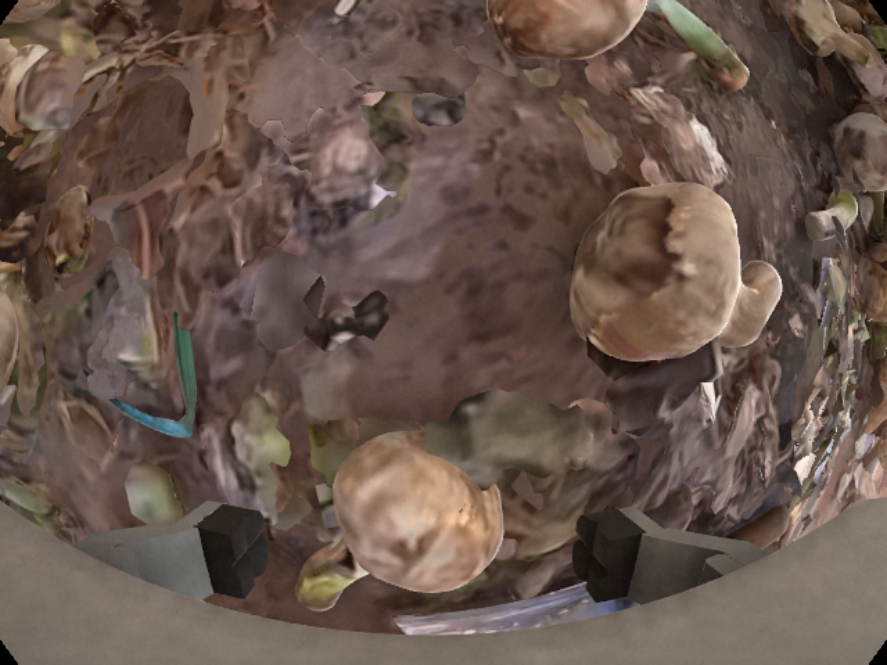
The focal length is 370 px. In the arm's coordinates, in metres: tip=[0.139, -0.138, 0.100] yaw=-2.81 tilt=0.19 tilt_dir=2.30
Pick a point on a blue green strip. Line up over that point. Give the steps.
Blue green strip: at (186, 358)
Where the gripper would land: (412, 475)
Error right in the picture ≈ -0.082 m
Error up in the picture ≈ 0.037 m
Picture right, in the arm's axes = (cos(yaw), sin(yaw)) = (cos(-2.81), sin(-2.81)) = (-0.946, -0.326)
Picture up, in the arm's axes = (-sin(yaw), cos(yaw)) = (0.326, -0.946)
Move = error right × picture right + error up × picture up = -0.082 × (-0.946, -0.326) + 0.037 × (0.326, -0.946) = (0.090, -0.008) m
Goal = tip + move = (0.139, -0.138) + (0.090, -0.008) = (0.229, -0.146) m
Distance to move = √(0.090² + (-0.008)²) = 0.090 m
Lined up before the move (within 0.02 m)? 0.090 ≥ 0.02, so no
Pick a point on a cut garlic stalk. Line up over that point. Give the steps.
Cut garlic stalk: at (822, 230)
Where the gripper would land: (412, 475)
Error right in the picture ≈ 0.185 m
Error up in the picture ≈ 0.100 m
Picture right, in the arm's axes = (cos(yaw), sin(yaw)) = (cos(-2.81), sin(-2.81)) = (-0.946, -0.326)
Picture up, in the arm's axes = (-sin(yaw), cos(yaw)) = (0.326, -0.946)
Move = error right × picture right + error up × picture up = 0.185 × (-0.946, -0.326) + 0.100 × (0.326, -0.946) = (-0.142, -0.155) m
Goal = tip + move = (0.139, -0.138) + (-0.142, -0.155) = (-0.003, -0.293) m
Distance to move = √((-0.142)² + (-0.155)²) = 0.210 m
Lined up before the move (within 0.02 m)? 0.210 ≥ 0.02, so no
